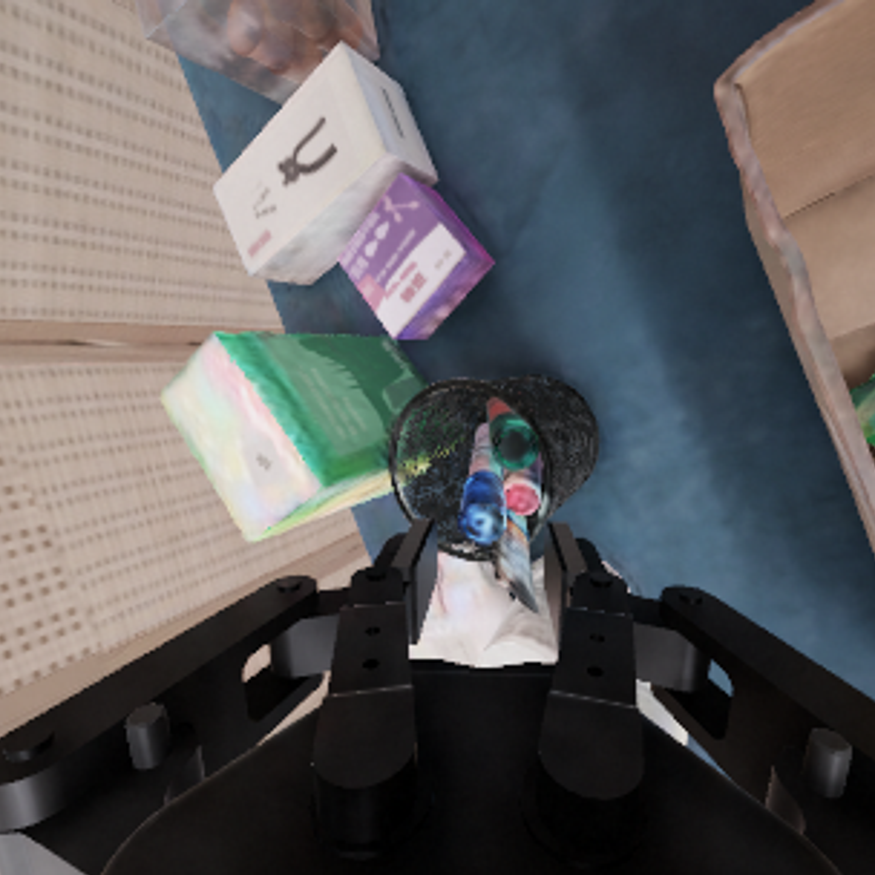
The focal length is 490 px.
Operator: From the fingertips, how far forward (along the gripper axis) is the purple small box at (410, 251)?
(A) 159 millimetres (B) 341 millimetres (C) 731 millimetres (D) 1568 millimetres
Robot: (A) 159 millimetres
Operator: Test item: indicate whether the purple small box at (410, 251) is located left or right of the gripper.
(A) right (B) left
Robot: (B) left
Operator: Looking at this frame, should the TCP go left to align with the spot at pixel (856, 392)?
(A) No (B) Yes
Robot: (A) No
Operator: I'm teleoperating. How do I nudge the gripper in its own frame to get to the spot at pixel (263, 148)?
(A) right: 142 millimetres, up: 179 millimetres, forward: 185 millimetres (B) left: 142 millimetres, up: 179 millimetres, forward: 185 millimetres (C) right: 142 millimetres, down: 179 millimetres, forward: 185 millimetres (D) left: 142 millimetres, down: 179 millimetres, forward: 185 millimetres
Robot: (B) left: 142 millimetres, up: 179 millimetres, forward: 185 millimetres
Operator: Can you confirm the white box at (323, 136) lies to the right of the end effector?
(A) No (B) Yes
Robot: (A) No
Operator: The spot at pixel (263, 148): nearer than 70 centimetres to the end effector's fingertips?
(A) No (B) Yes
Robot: (B) Yes
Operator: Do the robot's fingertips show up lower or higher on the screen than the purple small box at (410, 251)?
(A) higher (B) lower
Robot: (B) lower
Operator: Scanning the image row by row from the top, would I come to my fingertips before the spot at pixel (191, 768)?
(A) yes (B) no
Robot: (A) yes
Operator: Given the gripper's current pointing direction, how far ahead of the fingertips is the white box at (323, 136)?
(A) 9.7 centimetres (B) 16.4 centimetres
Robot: (B) 16.4 centimetres
